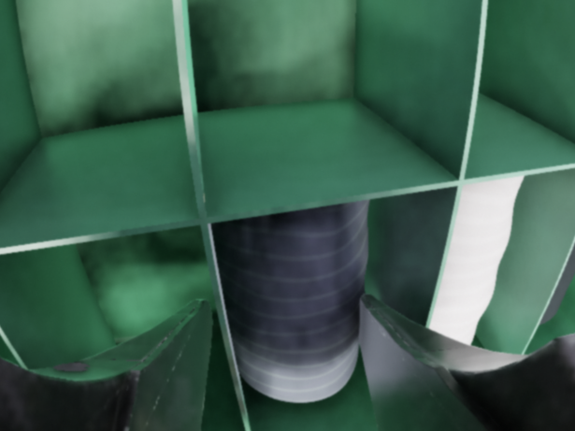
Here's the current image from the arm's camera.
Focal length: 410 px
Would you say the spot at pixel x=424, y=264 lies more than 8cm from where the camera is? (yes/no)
Yes
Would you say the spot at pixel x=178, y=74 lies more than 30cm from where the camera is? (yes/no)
No
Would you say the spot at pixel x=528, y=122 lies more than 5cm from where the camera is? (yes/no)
Yes
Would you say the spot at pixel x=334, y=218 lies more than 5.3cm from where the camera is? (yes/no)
Yes
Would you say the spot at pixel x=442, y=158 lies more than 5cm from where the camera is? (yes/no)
Yes
